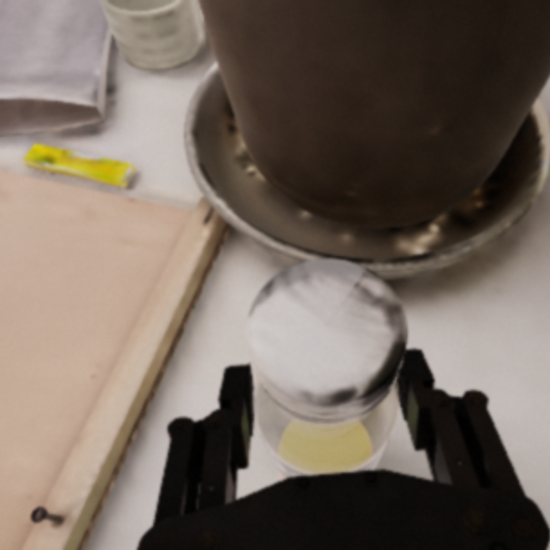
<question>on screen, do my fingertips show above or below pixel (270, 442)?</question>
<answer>Above.</answer>
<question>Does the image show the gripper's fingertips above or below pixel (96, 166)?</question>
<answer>Below.</answer>
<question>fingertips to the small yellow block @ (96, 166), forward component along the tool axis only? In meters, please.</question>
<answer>~0.267 m.</answer>
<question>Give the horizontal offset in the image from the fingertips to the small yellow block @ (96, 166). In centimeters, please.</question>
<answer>16.4 cm left.</answer>
